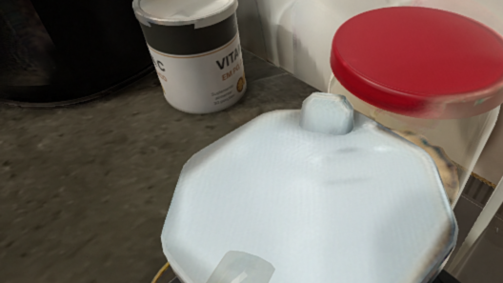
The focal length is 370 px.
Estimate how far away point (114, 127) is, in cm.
37.5
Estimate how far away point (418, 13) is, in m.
0.228
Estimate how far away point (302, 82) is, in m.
0.432
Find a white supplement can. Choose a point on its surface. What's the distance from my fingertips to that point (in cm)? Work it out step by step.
Where the fingertips would meet: pixel (310, 275), depth ~ 12.6 cm
White supplement can: pixel (213, 70), depth ~ 35.7 cm
Ahead = object depth - fingertip depth = 35.7 - 12.6 = 23.1 cm
Right of the fingertips ~ -9.1 cm
Down from the fingertips ~ -12.4 cm
Distance = sqrt(ahead**2 + right**2 + down**2) = sqrt(23.1**2 + (-9.1)**2 + (-12.4)**2) = 27.8 cm
